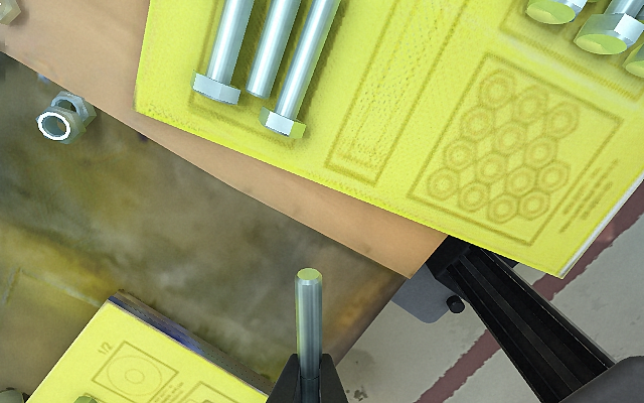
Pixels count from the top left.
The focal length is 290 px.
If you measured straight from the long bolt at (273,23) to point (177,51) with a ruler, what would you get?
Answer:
4.1 centimetres
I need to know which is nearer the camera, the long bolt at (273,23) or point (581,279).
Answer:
the long bolt at (273,23)
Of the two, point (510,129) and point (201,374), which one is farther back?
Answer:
point (201,374)
